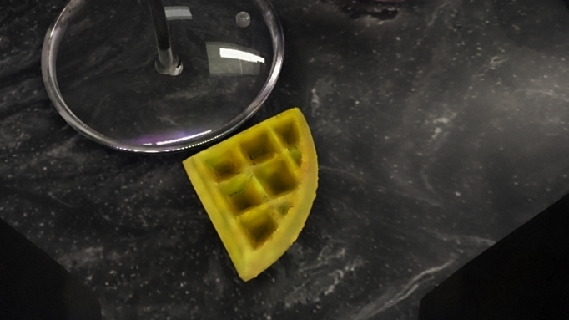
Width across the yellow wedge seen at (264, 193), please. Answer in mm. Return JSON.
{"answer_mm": 70}
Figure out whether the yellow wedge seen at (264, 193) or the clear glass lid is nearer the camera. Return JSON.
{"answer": "yellow wedge"}
